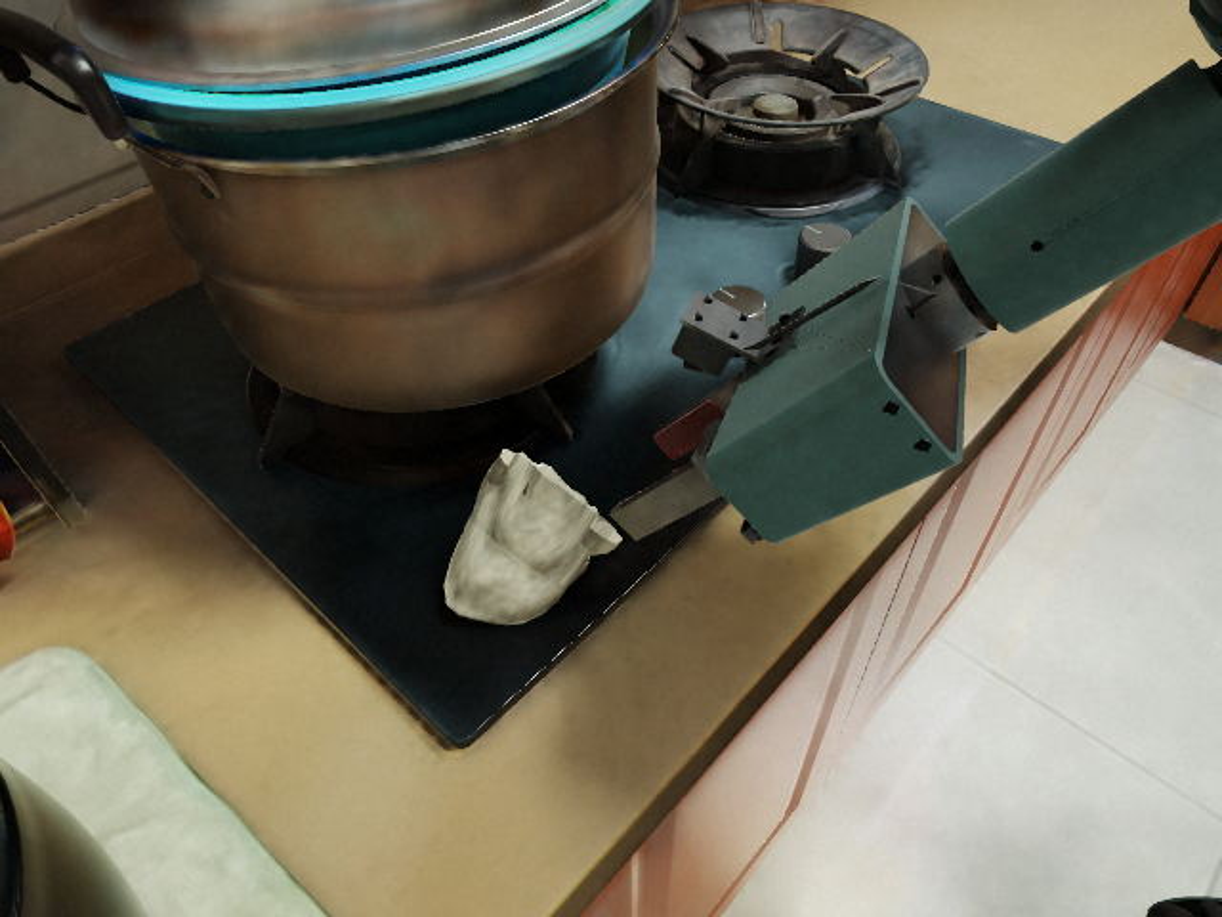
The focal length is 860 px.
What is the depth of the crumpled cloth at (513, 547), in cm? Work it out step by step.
Real size ≈ 8.8 cm
Edge pixels: (454, 612), (569, 487)
Size in the image = sqrt((569 - 454)^2 + (612 - 487)^2) = 170 px
Depth = focal length * real size / size in the image = 860 * 8.8 / 170 = 44.5 cm
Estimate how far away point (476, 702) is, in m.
0.42
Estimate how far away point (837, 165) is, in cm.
72.8
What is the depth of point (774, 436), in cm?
28.2
